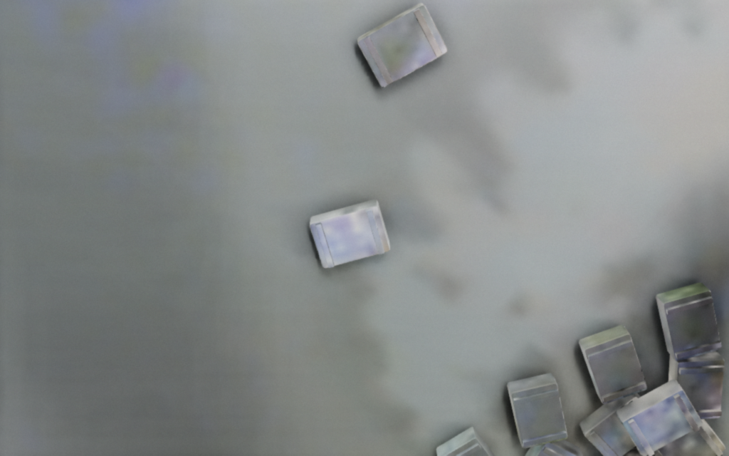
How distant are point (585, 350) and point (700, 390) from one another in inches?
0.67

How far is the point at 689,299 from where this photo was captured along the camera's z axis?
113mm

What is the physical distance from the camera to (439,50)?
4.03 inches

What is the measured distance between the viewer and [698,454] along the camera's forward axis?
0.120m

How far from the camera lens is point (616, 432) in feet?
0.390

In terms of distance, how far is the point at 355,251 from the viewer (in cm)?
11.1

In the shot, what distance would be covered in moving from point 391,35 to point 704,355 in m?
0.060

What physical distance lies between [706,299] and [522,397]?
0.089ft

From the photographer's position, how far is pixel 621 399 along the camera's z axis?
0.119 metres

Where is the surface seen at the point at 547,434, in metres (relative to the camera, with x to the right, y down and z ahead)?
(0.025, 0.028, 0.119)

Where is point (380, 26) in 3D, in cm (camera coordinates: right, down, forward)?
(0.2, -2.4, 10.3)

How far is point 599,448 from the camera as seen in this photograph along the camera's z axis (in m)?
0.120

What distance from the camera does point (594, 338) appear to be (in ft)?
0.382

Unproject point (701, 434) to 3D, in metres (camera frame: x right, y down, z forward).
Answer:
(0.046, 0.028, 0.118)

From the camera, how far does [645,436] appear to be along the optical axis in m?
0.114

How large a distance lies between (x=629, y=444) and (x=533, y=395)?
16 millimetres
